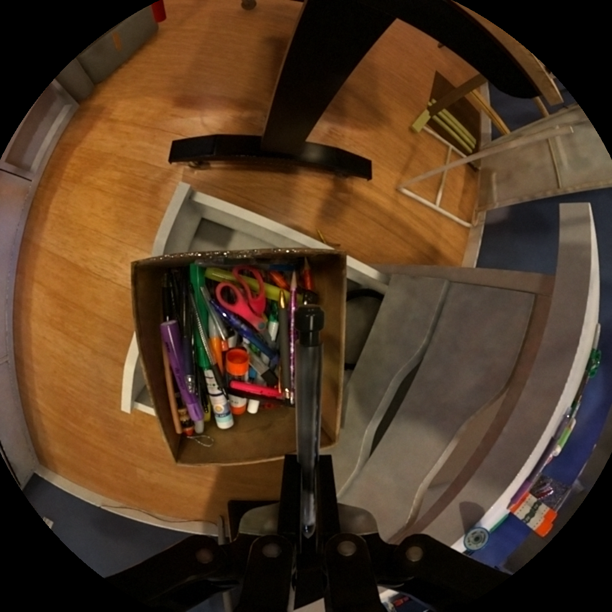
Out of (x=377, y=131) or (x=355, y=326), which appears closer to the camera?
(x=355, y=326)

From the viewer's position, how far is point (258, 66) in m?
0.569

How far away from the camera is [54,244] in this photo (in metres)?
0.484

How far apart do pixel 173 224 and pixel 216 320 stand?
5.00 inches

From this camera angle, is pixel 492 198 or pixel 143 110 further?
pixel 492 198

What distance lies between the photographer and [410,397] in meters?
0.220

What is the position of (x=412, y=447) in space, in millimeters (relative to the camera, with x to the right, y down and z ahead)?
(107, 142, 188)

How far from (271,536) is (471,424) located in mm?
385

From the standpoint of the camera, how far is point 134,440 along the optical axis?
684mm

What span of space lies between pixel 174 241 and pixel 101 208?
64.1 centimetres

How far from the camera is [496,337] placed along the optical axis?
151 millimetres

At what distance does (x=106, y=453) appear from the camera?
64.6cm

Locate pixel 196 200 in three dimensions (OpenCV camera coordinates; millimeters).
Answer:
(-136, -130, 247)

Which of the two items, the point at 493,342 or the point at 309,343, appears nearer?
the point at 309,343

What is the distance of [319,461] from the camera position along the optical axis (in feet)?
0.250

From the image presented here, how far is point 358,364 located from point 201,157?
0.624 metres

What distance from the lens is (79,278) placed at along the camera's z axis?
54.7 cm
